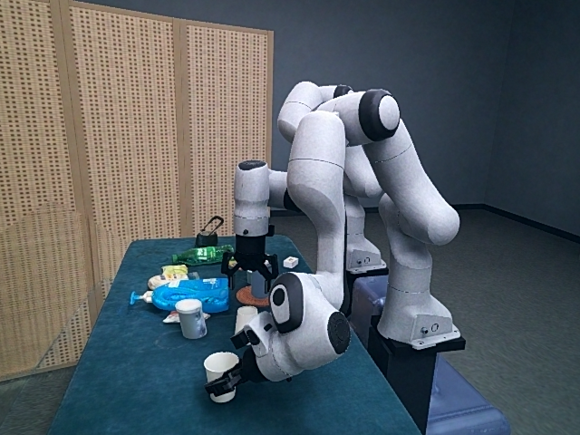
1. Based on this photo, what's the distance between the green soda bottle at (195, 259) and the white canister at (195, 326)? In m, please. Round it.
About 0.5 m, straight-line.
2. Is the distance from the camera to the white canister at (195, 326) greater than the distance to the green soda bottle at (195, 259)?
no
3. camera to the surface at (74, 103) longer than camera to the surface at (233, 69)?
no
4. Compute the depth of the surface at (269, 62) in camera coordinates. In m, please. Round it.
Approximately 2.3 m.
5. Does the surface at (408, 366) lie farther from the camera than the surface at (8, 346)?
no
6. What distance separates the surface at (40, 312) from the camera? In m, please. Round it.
About 2.0 m from the camera.
